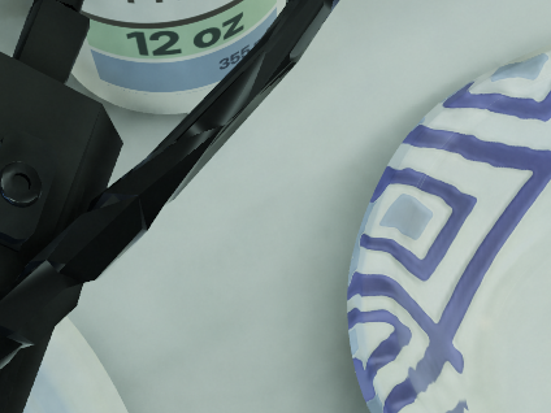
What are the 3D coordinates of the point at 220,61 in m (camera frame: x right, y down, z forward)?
(-0.013, -0.035, 1.023)

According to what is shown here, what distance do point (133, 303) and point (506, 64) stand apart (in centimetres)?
10.5

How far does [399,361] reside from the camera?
0.950m

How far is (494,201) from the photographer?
0.996 m

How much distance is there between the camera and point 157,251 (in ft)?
3.339

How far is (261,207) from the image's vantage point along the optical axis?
1.023m

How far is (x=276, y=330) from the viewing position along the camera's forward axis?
1.002 meters

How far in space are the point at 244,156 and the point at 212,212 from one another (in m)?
0.018

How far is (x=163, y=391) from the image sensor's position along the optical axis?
995 mm

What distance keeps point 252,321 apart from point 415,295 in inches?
1.97

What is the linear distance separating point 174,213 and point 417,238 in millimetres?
74

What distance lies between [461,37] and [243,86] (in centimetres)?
24.4

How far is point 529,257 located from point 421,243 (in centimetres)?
3.8

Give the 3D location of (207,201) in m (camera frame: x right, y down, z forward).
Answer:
(-0.016, -0.001, 1.025)

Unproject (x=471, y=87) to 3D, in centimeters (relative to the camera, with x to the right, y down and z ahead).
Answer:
(4.6, -2.8, 99.1)

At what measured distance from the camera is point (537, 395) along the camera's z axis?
38.80 inches

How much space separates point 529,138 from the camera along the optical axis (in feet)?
3.269

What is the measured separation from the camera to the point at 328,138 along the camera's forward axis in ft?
3.387
